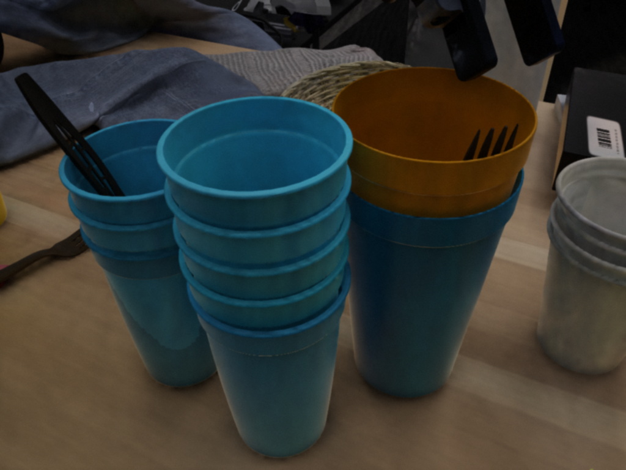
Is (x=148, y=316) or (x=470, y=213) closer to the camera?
(x=470, y=213)

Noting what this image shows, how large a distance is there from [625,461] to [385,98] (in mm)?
236

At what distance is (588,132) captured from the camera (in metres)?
0.484

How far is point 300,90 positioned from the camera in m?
0.579

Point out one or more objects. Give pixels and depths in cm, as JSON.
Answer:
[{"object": "cup", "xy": [609, 199], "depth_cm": 35.2}]

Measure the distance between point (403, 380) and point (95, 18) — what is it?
2.208 ft

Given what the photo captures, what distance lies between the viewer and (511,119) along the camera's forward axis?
27.8cm

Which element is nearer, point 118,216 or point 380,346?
point 118,216

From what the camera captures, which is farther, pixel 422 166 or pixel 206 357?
pixel 206 357

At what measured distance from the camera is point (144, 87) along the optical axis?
62.9cm

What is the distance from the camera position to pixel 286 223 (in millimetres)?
212

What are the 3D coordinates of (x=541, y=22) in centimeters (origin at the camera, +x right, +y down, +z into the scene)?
(10.6, -9.8, 26.8)

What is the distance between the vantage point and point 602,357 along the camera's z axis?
1.144 ft

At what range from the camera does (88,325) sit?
0.404 meters

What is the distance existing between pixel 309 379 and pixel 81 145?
0.162m

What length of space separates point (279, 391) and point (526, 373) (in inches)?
6.89

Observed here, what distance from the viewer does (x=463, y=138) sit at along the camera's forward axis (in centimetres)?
30.8

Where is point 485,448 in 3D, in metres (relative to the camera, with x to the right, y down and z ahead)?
(0.097, 0.119, 0.326)
